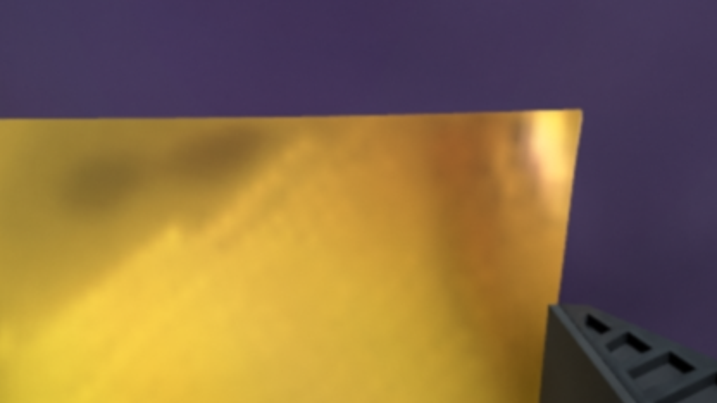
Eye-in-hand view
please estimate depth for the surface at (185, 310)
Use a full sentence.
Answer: Relative to the camera, the surface at (185, 310) sits at a depth of 97 mm.
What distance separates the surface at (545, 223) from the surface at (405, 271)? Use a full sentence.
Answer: The estimated distance from the surface at (405, 271) to the surface at (545, 223) is 19 mm.
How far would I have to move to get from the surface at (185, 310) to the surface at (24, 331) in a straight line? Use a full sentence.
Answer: In the real scene, the surface at (185, 310) and the surface at (24, 331) are separated by 20 mm, point to point.
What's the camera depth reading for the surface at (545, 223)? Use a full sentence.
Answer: From where the picture was taken, the surface at (545, 223) is about 103 mm away.
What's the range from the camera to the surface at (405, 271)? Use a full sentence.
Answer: The depth of the surface at (405, 271) is 101 mm.
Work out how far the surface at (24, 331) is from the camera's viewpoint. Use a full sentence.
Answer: From the viewpoint of this photo, the surface at (24, 331) is 94 mm away.
